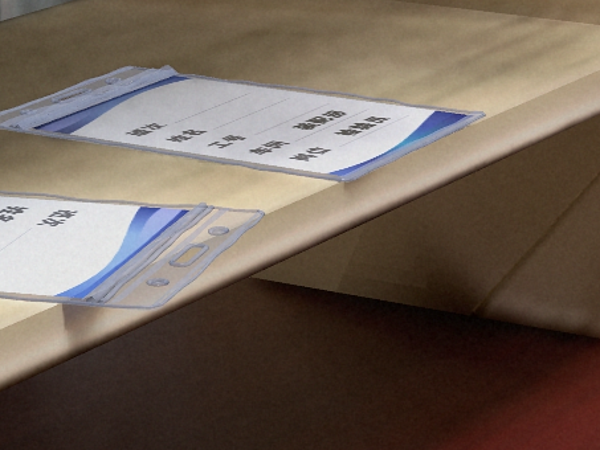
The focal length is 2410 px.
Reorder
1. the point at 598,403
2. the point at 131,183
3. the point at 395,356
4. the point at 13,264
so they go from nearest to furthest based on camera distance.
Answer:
the point at 13,264
the point at 131,183
the point at 598,403
the point at 395,356

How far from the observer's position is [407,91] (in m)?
0.667

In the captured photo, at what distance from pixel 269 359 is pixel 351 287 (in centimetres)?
6.6

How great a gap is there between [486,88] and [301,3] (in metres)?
0.129

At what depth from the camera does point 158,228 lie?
0.547 meters

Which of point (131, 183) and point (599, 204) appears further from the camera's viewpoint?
point (599, 204)

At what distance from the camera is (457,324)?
790 mm

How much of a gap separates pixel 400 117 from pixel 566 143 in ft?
0.447

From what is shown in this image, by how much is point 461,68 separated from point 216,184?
13.1cm

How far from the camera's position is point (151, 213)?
557 mm

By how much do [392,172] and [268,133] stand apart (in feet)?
0.128

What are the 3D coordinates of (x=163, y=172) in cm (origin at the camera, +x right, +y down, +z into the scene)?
(-3.4, -1.3, 59.6)

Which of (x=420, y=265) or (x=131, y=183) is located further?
(x=420, y=265)

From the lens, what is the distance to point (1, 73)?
70.0 cm

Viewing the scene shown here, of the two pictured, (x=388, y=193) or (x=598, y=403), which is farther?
(x=598, y=403)

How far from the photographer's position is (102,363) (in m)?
0.770

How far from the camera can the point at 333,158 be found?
0.599 metres

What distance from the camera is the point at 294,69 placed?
2.281 feet

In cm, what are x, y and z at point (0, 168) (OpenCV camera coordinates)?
(-7.5, -1.4, 60.3)

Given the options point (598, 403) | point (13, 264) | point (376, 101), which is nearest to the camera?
point (13, 264)

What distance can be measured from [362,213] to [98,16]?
204 mm

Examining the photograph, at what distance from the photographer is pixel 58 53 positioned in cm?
72.2

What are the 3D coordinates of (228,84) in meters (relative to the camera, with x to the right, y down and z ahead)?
(-0.020, -0.039, 0.674)
